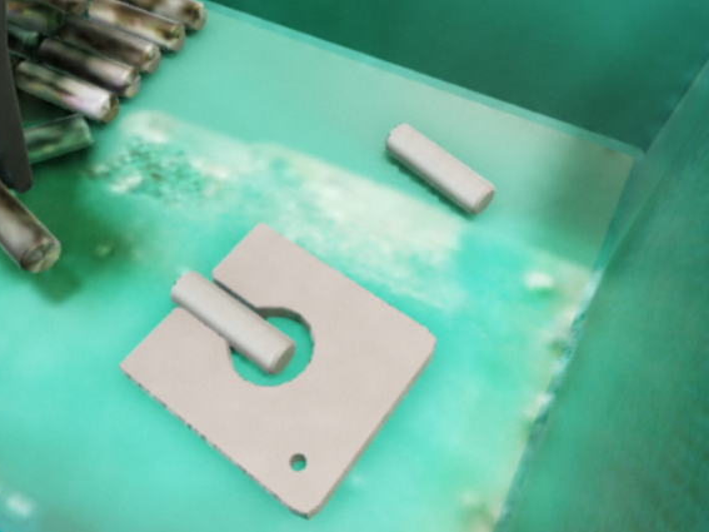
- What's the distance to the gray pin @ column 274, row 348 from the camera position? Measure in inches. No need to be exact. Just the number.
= 6
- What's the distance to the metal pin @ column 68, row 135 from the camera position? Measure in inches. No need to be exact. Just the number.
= 7
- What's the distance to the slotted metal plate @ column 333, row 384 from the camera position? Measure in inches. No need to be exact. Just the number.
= 6
